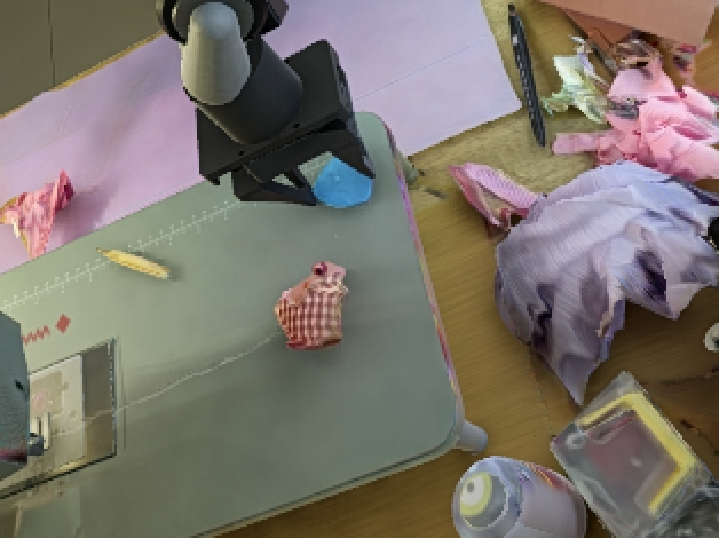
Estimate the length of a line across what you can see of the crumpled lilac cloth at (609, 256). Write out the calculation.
Real size ≈ 16.5 cm
Endpoints: (515, 336), (696, 185)
Size in the image = √((696 − 515)² + (336 − 185)²) = 236 px
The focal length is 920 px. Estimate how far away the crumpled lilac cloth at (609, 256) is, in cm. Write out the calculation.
Depth = focal length × real size / size in the image = 920 × 16.5 / 236 = 64.3 cm
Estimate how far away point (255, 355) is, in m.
0.63
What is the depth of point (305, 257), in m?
0.65
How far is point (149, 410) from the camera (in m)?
0.64
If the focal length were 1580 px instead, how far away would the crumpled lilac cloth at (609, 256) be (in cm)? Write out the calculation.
Depth = focal length × real size / size in the image = 1580 × 16.5 / 236 = 110.5 cm
